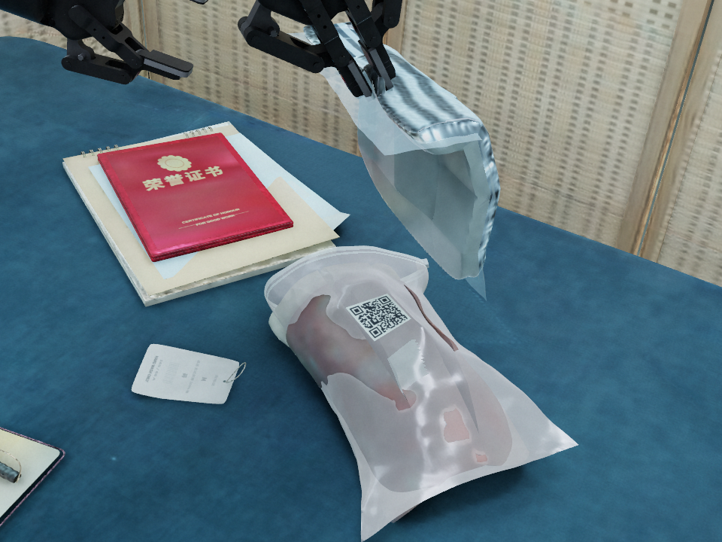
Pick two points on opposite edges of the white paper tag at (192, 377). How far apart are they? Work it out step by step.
Physical size ≈ 8.2 cm
Edge pixels: (140, 367), (231, 386)
Size in pixels = √((231 − 140)² + (386 − 367)²) = 93 px
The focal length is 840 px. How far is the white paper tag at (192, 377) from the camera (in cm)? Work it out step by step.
Distance = focal length × physical size ÷ size in pixels = 840 × 8.2 ÷ 93 = 74.1 cm
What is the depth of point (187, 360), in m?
0.767
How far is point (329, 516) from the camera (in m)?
0.663
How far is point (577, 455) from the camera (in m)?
0.749
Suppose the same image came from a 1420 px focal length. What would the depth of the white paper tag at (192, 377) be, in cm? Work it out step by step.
Distance = focal length × physical size ÷ size in pixels = 1420 × 8.2 ÷ 93 = 125.2 cm
